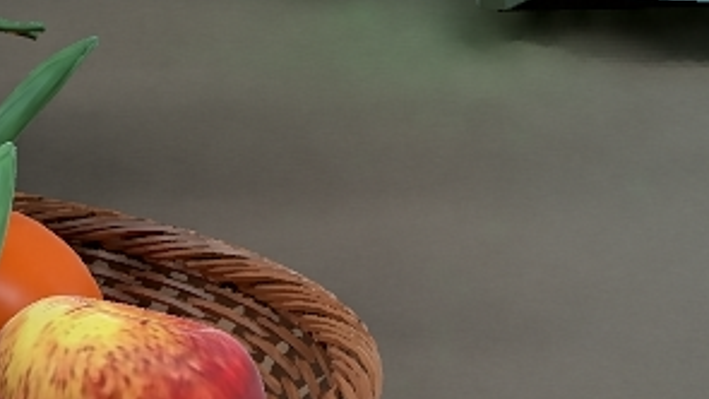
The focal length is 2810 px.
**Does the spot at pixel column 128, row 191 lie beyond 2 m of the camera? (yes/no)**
no

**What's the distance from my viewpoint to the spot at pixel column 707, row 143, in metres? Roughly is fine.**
1.07

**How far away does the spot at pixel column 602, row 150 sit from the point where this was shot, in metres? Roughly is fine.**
1.06

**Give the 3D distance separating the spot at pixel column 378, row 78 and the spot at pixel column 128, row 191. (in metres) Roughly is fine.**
0.16

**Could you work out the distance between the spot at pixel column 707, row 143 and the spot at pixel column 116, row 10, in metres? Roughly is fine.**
0.30

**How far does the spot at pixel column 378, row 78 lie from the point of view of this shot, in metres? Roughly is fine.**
1.14

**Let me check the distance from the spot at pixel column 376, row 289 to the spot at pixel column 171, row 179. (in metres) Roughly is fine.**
0.13

